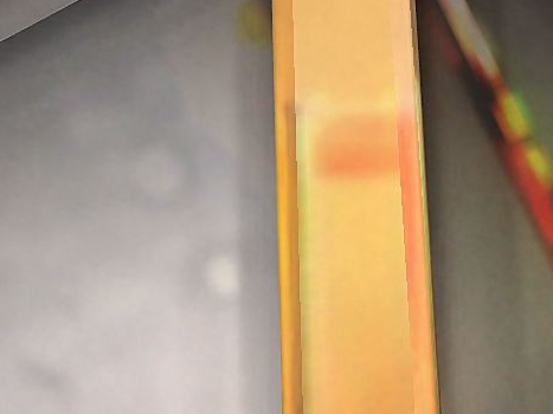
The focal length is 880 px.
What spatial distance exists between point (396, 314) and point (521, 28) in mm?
68

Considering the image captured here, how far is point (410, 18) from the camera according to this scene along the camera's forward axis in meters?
0.164

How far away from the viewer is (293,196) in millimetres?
169

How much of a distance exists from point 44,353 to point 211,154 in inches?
2.26

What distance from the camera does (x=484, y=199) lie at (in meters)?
0.184

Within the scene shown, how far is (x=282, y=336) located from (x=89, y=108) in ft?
0.232

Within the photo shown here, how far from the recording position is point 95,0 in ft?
0.657

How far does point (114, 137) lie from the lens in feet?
0.657

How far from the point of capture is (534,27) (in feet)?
0.594

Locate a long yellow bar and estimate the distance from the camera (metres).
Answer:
(342, 398), 0.168 metres

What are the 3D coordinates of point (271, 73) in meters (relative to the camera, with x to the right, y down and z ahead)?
(-0.001, -0.030, 0.193)

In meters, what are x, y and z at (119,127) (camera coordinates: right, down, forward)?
(-0.035, -0.018, 0.200)

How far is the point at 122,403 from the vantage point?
20.2cm

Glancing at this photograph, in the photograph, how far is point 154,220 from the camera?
7.84 inches
